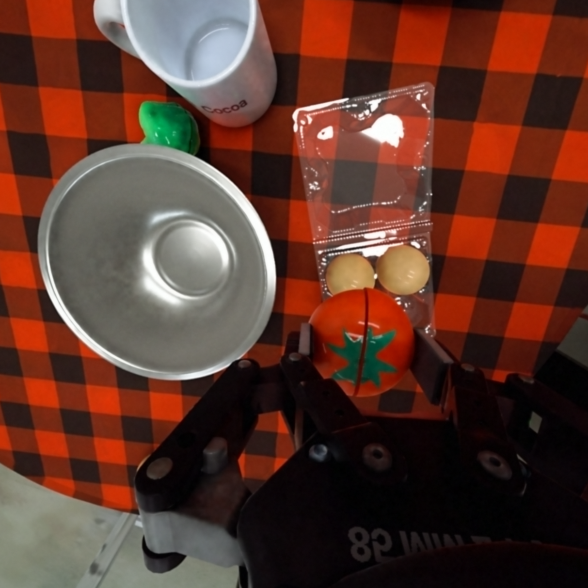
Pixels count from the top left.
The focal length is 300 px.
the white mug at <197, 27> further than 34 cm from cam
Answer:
no
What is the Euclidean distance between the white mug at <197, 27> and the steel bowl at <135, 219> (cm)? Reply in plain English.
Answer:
About 17.4 cm, straight-line.
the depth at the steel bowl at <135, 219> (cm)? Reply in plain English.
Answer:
Somewhere near 29.6 cm.
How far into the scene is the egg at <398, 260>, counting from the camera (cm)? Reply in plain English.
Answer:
About 24.7 cm.
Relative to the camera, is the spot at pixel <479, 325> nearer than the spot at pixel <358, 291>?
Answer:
no
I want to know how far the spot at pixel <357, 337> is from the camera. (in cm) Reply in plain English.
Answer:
About 14.1 cm from the camera.
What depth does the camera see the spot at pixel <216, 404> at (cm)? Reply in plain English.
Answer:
Its depth is about 9.3 cm.
